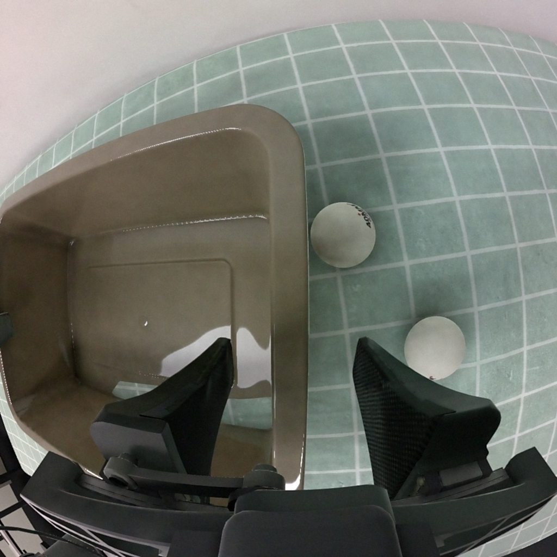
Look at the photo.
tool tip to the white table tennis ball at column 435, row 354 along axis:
1.4 cm.
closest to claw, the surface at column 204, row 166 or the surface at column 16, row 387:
The surface at column 204, row 166.
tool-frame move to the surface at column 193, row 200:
Left: 6.9 cm, then up: 6.4 cm, then forward: 8.3 cm.
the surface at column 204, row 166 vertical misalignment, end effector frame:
Up: 8.3 cm.
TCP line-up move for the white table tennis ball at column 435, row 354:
Right: 7.9 cm, then down: 1.3 cm.
